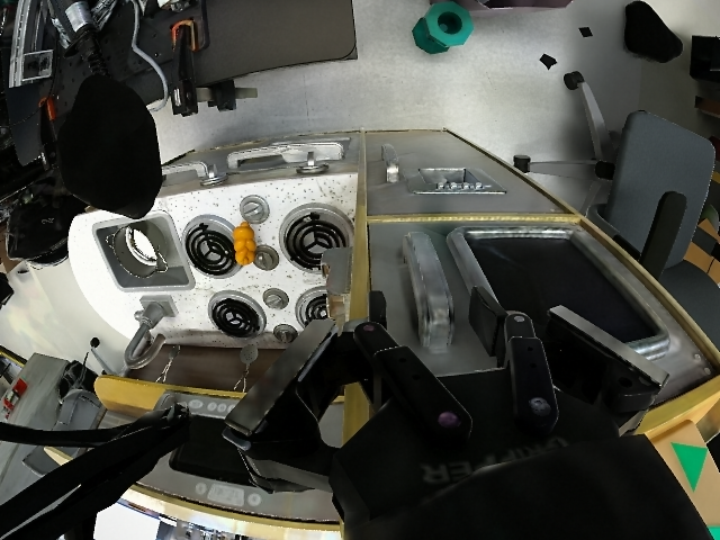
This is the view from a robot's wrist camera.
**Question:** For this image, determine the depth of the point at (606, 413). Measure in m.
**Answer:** 0.065 m

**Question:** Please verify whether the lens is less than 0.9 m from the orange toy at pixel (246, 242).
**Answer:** yes

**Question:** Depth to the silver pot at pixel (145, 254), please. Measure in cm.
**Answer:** 63.2 cm

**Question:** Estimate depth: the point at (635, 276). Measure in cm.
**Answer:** 21.9 cm

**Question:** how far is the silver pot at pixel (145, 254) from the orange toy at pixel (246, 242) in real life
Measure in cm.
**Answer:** 34.2 cm

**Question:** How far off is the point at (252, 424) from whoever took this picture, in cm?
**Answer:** 6.8 cm

